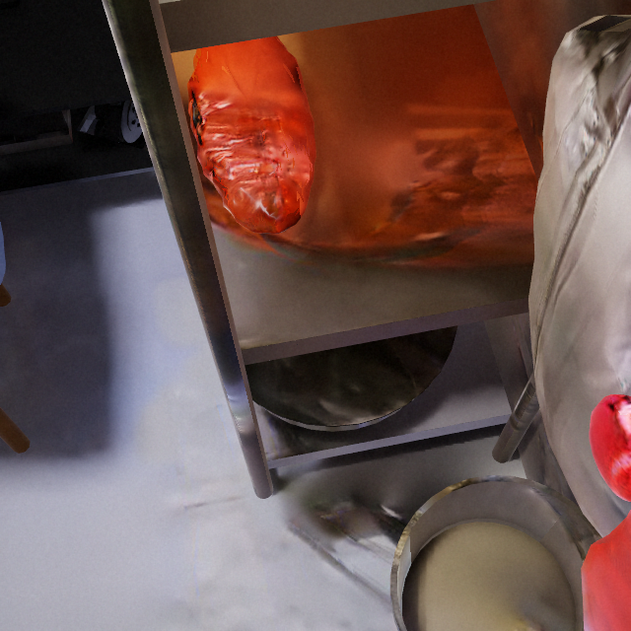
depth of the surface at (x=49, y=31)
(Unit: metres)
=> It's about 1.30 m away.
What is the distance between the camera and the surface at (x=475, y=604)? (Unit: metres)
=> About 1.05 m.
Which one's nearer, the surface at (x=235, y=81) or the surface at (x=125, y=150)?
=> Closer: the surface at (x=235, y=81)
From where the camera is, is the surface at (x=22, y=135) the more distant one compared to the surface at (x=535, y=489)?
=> Yep.
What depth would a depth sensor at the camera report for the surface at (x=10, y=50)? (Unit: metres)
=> Depth: 1.29 m.
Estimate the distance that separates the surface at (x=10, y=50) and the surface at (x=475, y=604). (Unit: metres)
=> Roughly 0.98 m.
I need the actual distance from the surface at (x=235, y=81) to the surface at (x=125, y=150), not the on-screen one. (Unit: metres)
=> Approximately 0.49 m.
